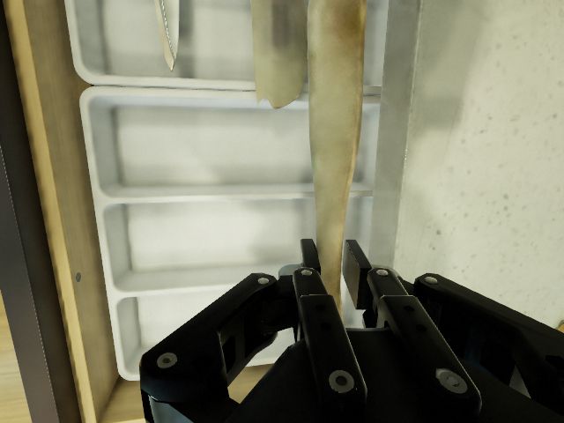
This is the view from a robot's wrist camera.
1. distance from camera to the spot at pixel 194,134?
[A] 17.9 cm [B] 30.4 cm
B
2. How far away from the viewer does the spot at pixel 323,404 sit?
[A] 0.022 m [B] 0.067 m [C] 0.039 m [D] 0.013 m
B
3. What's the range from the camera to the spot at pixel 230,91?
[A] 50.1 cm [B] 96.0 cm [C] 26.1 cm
C
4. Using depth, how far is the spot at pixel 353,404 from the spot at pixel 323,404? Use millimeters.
7 mm.
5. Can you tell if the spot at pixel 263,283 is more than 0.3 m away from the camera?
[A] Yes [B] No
B
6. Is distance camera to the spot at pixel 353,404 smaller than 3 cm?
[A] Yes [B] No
B
